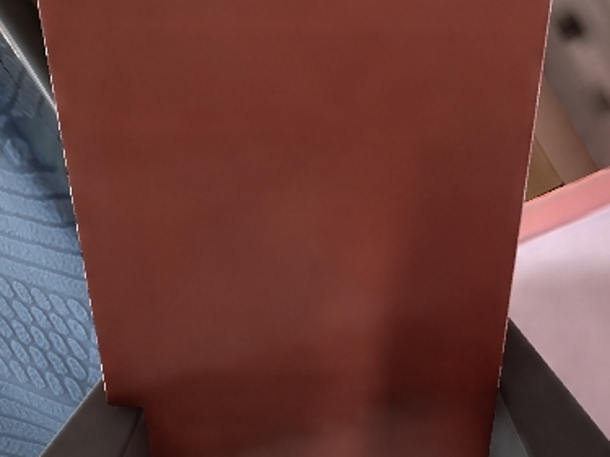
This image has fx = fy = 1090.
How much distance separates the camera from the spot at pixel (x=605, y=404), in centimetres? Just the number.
45.1
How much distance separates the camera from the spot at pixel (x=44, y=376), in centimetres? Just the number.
56.7
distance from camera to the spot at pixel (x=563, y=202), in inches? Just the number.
16.7
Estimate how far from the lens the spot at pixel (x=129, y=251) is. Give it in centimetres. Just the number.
8.4
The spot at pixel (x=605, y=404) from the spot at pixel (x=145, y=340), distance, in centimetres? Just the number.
39.1
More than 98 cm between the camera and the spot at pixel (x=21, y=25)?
No.
